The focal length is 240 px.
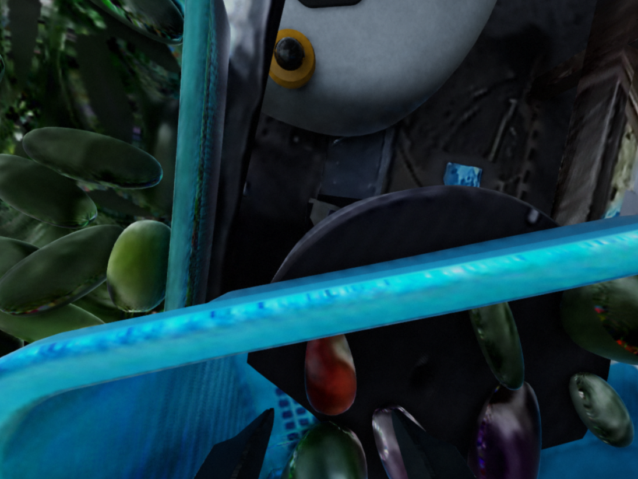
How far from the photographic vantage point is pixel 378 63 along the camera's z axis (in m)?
0.350

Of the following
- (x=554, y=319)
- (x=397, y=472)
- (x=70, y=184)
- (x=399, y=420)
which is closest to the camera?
(x=399, y=420)

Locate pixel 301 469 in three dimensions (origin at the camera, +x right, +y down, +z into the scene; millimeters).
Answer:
(-10, 147, 152)

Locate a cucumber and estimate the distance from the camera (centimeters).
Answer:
(496, 326), 15.2 centimeters

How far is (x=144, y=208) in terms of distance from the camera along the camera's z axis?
0.634 feet

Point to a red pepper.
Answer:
(323, 378)

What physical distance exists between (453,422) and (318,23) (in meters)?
0.481

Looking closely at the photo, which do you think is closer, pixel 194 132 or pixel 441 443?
pixel 441 443

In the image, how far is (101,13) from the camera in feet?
0.541

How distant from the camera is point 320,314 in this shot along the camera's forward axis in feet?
0.194

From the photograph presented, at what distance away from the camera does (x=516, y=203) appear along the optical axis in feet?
0.551

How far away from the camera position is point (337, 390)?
14.4 cm

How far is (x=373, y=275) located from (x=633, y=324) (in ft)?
0.608

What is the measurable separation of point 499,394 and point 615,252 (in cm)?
17.4

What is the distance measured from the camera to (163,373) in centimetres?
11.5

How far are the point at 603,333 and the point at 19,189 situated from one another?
12.60 inches

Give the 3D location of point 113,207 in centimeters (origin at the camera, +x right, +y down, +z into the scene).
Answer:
(-14.8, -2.3, 18.8)

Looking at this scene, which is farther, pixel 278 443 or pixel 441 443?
pixel 278 443

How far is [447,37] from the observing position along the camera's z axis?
355 mm
